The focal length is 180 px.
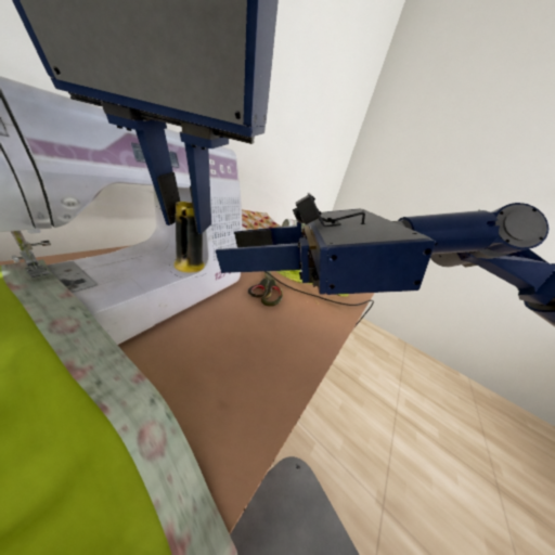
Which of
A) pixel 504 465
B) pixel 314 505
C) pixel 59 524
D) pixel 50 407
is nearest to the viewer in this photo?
pixel 59 524

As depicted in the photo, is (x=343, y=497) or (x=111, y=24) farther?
(x=343, y=497)

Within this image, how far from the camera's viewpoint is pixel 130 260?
316mm

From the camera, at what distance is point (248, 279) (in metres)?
0.503

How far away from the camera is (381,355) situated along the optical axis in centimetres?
139.7

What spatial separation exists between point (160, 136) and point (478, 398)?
2102 mm

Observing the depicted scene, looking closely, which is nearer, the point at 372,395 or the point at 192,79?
the point at 192,79

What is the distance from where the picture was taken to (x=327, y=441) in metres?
0.854

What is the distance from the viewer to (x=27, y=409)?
15.9 cm

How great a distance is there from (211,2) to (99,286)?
31.2 cm

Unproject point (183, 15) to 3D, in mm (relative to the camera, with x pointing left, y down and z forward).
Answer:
(52, -146, 99)

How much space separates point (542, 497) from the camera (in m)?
0.844

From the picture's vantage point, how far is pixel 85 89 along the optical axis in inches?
5.11

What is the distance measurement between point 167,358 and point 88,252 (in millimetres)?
413

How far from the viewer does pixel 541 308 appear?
0.707 ft

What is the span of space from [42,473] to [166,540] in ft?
0.364

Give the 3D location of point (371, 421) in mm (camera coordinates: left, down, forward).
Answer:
(-514, 787, 972)
